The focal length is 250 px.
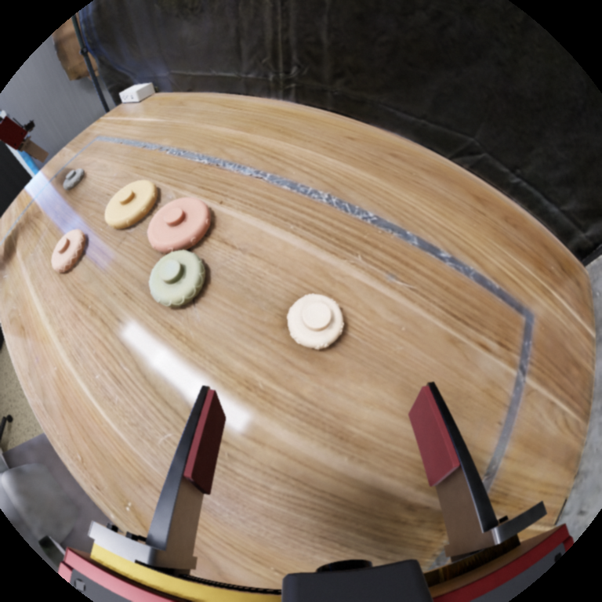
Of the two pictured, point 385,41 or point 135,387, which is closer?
point 135,387

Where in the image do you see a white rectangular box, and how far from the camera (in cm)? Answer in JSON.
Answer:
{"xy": [138, 94], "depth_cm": 49.2}

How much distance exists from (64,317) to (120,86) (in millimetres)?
943

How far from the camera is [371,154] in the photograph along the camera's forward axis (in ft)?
1.164

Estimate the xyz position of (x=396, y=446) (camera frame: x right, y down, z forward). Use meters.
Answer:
(0.088, 0.134, 0.194)

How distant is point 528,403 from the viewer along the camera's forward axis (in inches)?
7.90

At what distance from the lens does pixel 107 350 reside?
0.222 metres

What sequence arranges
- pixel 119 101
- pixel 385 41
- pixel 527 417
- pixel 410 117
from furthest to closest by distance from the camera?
pixel 119 101
pixel 410 117
pixel 385 41
pixel 527 417

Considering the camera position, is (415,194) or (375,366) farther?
(415,194)

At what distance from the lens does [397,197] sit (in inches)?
12.36

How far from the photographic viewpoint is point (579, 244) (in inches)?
11.13

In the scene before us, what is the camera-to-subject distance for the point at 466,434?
194mm

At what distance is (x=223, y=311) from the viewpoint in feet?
0.800

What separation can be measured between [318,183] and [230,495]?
377mm

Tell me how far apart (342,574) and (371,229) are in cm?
30.7

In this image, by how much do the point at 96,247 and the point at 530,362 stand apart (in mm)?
616

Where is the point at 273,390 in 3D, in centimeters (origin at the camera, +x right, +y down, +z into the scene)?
(-2.4, 8.0, 21.5)

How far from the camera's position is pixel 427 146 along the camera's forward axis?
38.1 cm
